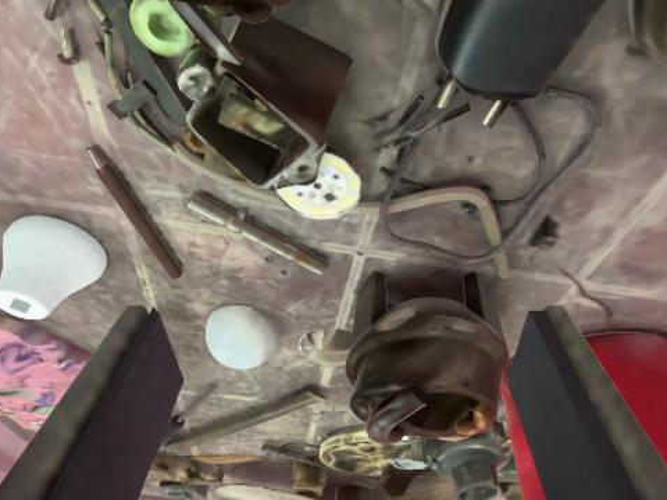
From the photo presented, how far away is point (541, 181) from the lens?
0.222 metres

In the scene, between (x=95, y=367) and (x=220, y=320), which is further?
(x=220, y=320)

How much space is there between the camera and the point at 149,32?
166 millimetres

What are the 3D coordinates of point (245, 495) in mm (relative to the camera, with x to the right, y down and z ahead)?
(-120, 336, 608)

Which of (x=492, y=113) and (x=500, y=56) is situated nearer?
(x=500, y=56)

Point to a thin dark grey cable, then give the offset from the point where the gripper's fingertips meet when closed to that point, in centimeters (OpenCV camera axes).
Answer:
(413, 149), offset (3.6, -6.8, 11.9)

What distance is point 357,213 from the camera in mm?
244

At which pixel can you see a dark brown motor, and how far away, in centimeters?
[424, 356], 23.5 centimeters

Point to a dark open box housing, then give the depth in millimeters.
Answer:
(254, 86), 149 millimeters

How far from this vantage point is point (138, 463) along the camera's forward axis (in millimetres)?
77

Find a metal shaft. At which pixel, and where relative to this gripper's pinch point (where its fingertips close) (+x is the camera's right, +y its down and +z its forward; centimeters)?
[253, 235], offset (-4.9, -2.8, 17.1)

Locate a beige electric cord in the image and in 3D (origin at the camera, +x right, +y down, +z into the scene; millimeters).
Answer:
[424,195], at (48, -29, 228)

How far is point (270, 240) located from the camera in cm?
26.4

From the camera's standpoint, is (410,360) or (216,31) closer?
(216,31)

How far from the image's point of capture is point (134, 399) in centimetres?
7.5

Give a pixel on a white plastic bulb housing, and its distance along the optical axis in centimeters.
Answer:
(29,259), 26.5 centimeters

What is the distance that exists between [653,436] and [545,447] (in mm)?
263

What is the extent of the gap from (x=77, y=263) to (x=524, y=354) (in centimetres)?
27.6

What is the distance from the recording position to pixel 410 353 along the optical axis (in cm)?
23.7

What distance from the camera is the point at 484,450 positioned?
0.433 meters

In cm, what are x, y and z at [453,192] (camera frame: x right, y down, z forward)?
(6.3, -3.0, 22.3)

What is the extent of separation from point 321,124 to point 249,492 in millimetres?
569

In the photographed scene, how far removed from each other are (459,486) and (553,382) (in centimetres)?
42.6
